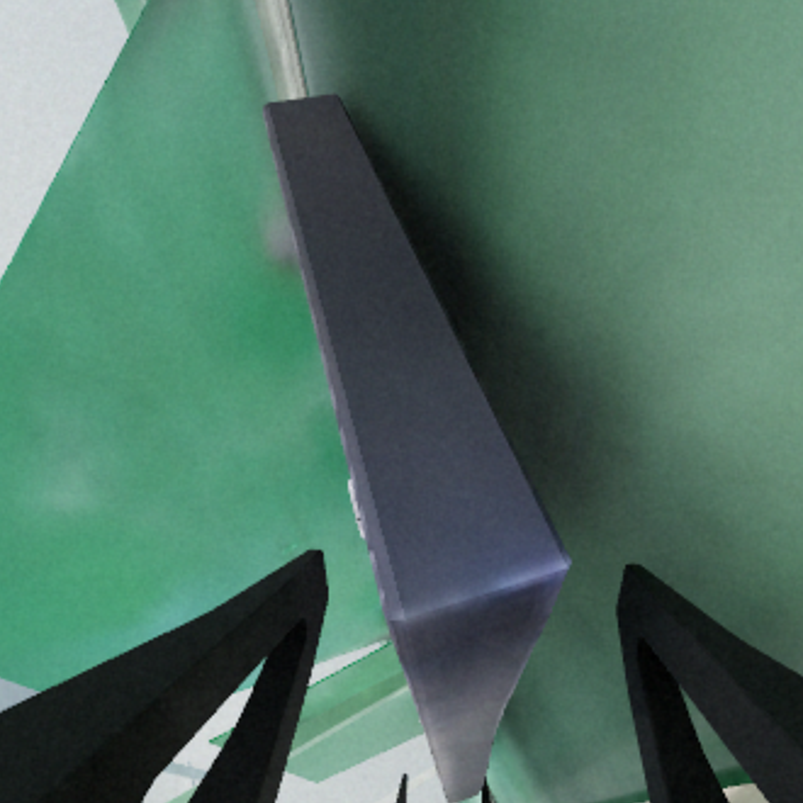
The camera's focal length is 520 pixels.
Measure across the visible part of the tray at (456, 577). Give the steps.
Real size ≈ 3.1 cm
Edges: (345, 458), (496, 408)
Apparent size = sqrt((496 - 345)^2 + (458 - 408)^2) = 159 px
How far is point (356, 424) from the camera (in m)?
0.10
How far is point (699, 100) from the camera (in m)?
0.08
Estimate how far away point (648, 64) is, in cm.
8.4
